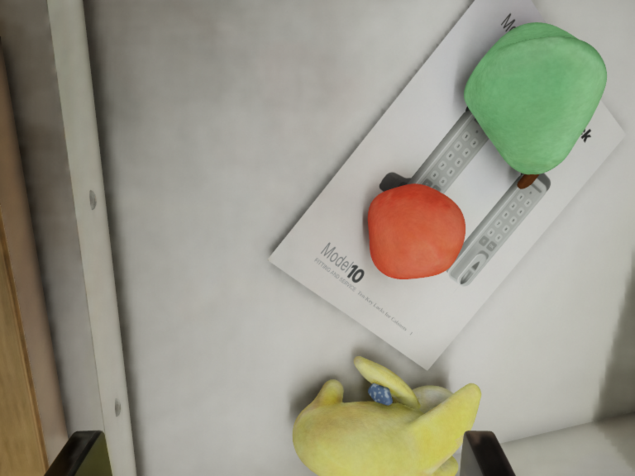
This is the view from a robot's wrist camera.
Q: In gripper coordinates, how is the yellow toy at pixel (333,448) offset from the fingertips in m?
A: Right: 0.018 m, down: 0.116 m and forward: 0.121 m
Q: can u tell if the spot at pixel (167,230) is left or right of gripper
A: Left
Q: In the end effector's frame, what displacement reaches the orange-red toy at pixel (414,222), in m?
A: Right: 0.059 m, up: 0.018 m and forward: 0.133 m
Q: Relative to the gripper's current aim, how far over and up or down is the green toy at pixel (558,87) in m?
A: Right: 0.126 m and up: 0.085 m
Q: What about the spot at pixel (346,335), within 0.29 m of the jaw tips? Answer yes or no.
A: Yes
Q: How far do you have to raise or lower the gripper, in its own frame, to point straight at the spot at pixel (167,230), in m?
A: Up: 0.011 m
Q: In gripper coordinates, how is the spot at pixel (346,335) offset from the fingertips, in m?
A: Right: 0.027 m, down: 0.073 m and forward: 0.176 m
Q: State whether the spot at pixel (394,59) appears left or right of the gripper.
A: Right
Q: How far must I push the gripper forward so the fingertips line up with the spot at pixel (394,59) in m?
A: 0.181 m
